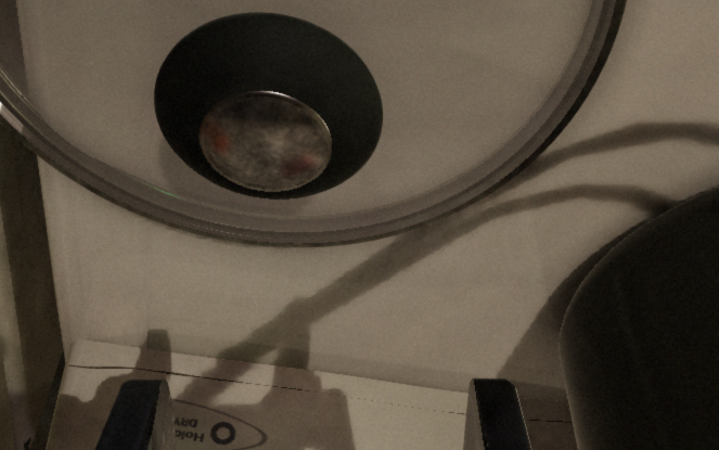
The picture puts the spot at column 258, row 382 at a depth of 13.1 in.
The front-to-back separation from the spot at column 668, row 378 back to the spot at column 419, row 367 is 5.0 in.
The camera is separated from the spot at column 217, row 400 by 12.8 in.
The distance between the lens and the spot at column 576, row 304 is 10.9 in.
